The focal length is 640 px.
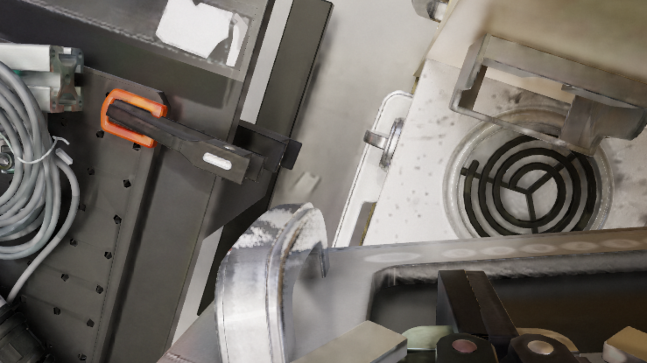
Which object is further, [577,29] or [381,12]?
[381,12]

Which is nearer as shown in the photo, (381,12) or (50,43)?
(50,43)

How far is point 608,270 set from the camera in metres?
0.257

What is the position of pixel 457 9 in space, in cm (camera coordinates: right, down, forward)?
(4.4, -5.7, 21.1)

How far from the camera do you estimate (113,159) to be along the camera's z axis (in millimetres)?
409

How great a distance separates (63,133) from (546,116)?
0.358 meters

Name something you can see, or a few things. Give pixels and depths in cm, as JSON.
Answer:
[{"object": "coiled grey cable", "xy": [28, 115], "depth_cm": 35.9}, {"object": "silver knob", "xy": [374, 137], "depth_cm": 57.3}]

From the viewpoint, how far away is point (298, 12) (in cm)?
101.8

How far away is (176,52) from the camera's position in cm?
40.5

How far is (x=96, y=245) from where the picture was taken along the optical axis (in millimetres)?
419

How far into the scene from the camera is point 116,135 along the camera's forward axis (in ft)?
1.303

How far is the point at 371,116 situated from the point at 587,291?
0.868 metres

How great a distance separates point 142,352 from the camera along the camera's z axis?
43.9cm

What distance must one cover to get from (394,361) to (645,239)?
0.654ft

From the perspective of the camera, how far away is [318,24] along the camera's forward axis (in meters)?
1.016

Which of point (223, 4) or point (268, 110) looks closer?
point (223, 4)

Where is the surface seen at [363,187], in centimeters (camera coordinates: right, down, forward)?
(4.3, 0.6, 67.6)

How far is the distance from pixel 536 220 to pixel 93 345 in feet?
1.136
